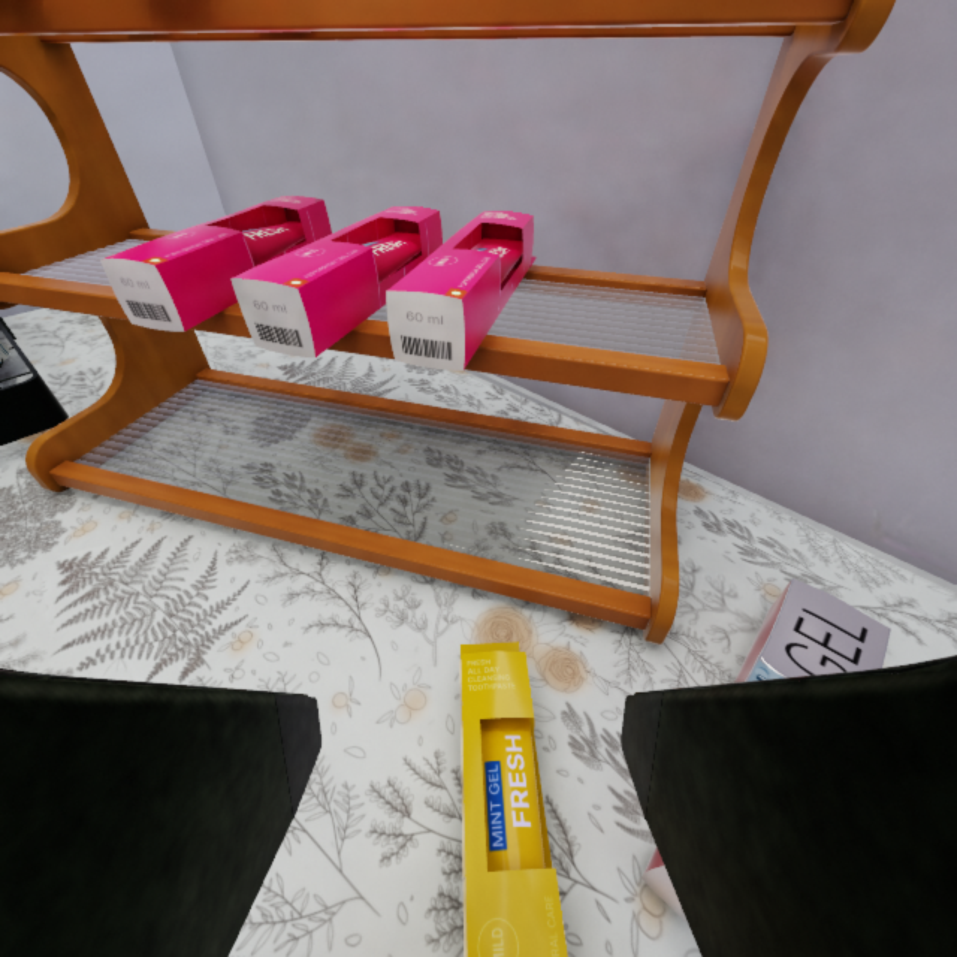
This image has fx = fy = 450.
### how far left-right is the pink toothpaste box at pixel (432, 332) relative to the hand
Left: 1.8 centimeters

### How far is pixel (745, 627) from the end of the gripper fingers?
27.4 centimeters

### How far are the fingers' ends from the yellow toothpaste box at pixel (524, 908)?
14.5 centimeters

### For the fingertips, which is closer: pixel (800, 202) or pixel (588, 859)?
Pixel (588, 859)

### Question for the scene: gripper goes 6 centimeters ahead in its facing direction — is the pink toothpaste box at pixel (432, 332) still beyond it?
Yes

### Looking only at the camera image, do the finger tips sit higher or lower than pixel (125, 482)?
Lower

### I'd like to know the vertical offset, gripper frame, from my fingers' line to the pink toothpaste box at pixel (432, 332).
Up: 7.1 centimeters

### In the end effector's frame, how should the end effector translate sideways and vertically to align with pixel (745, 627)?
Right: 17.4 centimeters, down: 10.7 centimeters

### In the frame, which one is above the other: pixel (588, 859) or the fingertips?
The fingertips

